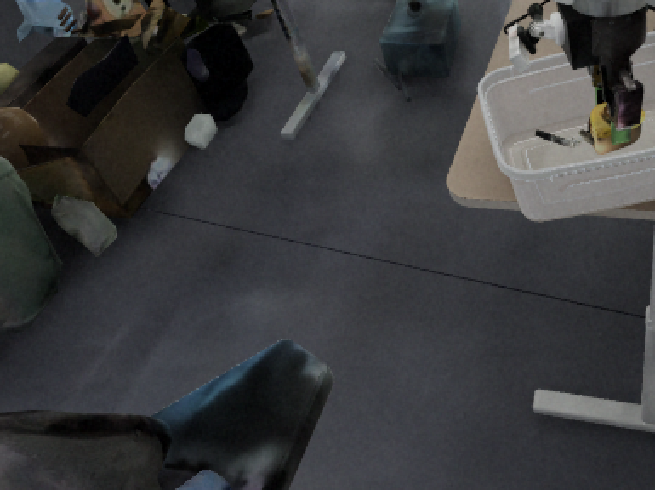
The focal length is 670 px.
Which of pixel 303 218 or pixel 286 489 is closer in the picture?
pixel 286 489

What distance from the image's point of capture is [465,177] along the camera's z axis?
2.922ft

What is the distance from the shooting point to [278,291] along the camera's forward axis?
6.894ft

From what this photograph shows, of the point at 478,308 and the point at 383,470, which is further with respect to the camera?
the point at 478,308

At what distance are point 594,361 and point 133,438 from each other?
111.3cm

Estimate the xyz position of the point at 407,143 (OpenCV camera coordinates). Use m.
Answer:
(0.293, -0.366, 2.393)

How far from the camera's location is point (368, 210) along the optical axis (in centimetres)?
222.3

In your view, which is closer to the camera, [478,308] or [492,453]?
[492,453]

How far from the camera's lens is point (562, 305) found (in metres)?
1.743

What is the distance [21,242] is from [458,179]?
1.726m

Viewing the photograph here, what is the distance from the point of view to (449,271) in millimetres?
1942

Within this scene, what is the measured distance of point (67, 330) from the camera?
227.1 cm

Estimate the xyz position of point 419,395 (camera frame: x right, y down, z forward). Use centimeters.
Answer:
(23.9, 38.2, 170.7)

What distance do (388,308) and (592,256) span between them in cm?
59.9

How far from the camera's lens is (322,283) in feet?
6.785

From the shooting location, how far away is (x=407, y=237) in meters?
2.086

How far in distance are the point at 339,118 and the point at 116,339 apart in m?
1.132

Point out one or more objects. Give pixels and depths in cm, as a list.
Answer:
- tape measure (592, 136): 79.0 cm
